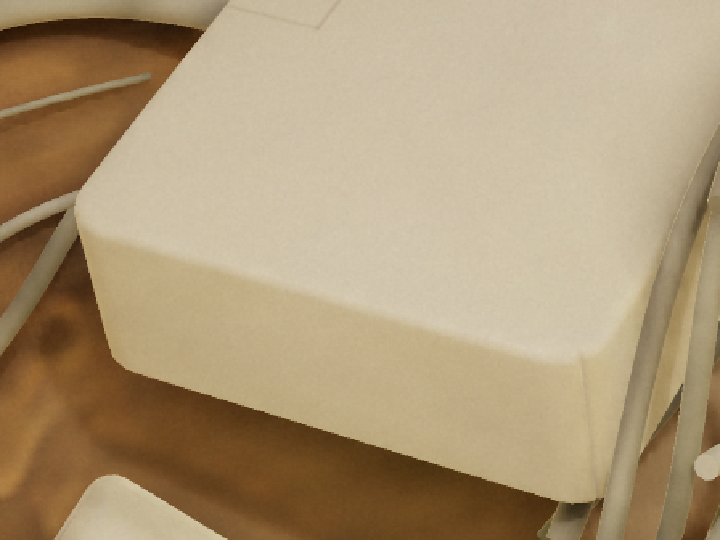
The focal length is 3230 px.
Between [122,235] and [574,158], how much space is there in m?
0.06

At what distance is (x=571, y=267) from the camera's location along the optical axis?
1.223 ft

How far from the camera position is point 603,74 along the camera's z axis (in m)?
0.40

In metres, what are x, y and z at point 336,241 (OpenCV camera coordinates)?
(-0.003, -0.003, 0.380)

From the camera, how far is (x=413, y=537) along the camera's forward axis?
43.3cm

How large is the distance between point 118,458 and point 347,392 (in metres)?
0.06

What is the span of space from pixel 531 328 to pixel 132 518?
5.7 cm

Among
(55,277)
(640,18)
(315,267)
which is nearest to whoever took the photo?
(315,267)

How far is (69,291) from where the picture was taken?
0.44m

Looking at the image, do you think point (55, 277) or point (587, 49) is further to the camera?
point (55, 277)

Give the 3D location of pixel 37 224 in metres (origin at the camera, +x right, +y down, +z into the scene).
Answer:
(-0.044, -0.006, 0.443)

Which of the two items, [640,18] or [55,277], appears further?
[55,277]

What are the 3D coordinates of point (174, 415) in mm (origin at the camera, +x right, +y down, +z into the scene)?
(-25, 20, 437)

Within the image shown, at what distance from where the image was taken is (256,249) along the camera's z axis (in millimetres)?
381

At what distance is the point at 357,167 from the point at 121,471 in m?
0.07

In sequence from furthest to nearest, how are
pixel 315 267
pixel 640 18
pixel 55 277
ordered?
1. pixel 55 277
2. pixel 640 18
3. pixel 315 267

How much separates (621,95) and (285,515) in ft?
0.26

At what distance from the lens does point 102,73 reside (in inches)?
17.58

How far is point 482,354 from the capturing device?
0.37m

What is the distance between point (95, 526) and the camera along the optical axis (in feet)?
1.28

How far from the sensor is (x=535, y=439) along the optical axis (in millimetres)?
374

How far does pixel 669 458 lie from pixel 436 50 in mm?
69
